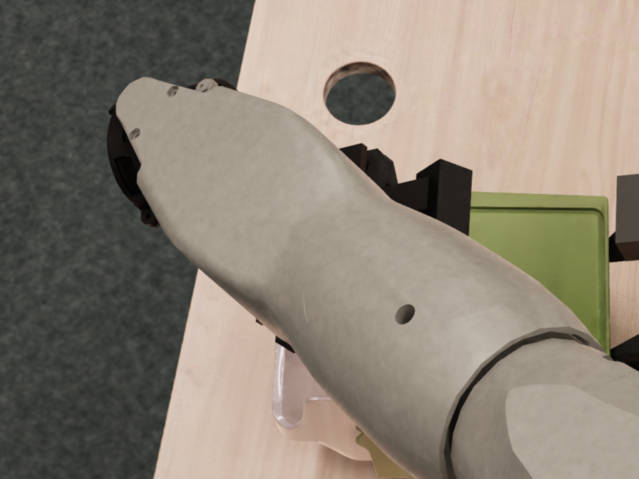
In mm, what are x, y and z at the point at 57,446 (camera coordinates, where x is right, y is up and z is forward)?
(-243, -193, 2233)

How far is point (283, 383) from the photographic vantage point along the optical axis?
148.5cm

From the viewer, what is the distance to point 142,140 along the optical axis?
125.4 cm

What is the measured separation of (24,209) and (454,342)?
4.400 feet

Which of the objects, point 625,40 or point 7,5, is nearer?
point 625,40

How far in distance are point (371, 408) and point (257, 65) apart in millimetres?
634

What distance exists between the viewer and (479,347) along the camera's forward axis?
104.5cm

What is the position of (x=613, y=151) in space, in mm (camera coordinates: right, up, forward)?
(199, 60, 1629)

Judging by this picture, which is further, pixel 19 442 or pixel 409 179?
pixel 19 442

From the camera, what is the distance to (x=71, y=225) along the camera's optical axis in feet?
7.654

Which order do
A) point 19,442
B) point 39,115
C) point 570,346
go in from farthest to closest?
point 39,115, point 19,442, point 570,346

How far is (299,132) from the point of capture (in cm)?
119.0

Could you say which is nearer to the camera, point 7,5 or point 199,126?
point 199,126

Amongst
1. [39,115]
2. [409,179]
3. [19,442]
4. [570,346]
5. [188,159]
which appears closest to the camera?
[570,346]

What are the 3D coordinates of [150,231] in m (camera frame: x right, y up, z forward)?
(-0.163, 0.008, 2.323)

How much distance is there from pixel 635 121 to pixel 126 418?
0.761 meters

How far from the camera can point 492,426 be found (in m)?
1.013

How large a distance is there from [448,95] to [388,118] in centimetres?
4.5

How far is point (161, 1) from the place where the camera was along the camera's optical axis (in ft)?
7.993

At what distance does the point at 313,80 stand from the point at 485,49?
0.122 metres

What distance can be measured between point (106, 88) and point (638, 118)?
0.874 meters

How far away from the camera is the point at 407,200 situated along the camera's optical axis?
134.1 cm

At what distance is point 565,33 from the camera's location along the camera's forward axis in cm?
167.2
